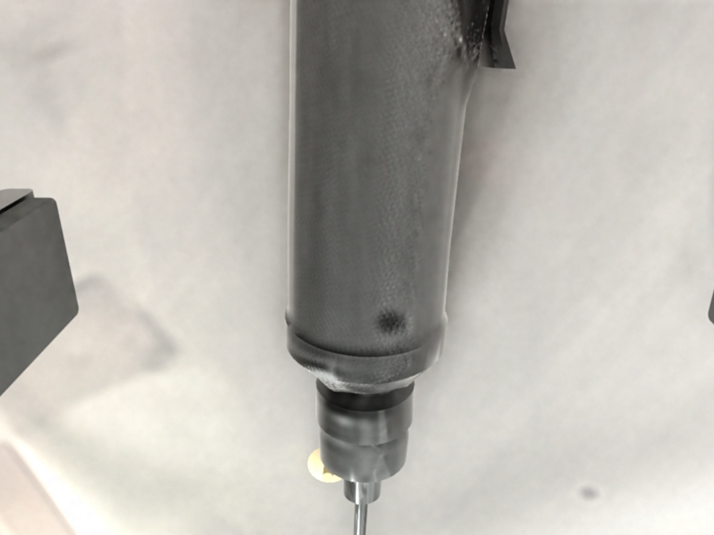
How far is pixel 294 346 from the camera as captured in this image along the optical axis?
5.24 inches

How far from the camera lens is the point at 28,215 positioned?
3.07 inches

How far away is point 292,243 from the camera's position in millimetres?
129

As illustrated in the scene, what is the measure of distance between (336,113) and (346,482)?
8.9cm

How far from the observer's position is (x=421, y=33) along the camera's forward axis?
10.5cm

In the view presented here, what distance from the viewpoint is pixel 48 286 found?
0.083 metres

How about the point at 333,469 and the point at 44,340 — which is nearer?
the point at 44,340

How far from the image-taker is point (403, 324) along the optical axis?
12.4cm

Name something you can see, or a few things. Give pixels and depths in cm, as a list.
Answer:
- grey electric screwdriver (363, 344): 12.4 cm

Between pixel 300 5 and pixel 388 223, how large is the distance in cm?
4.1

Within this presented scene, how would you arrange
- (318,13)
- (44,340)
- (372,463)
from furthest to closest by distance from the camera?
(372,463), (318,13), (44,340)

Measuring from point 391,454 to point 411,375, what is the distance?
0.080 ft

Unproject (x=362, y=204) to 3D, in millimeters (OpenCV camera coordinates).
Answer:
(1, -12, 115)

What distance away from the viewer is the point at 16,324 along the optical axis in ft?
0.249

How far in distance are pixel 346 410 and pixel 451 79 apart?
0.072m

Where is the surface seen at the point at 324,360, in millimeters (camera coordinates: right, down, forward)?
(-7, 19, 127)

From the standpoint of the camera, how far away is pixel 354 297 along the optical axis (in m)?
0.121

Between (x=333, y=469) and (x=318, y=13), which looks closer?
(x=318, y=13)
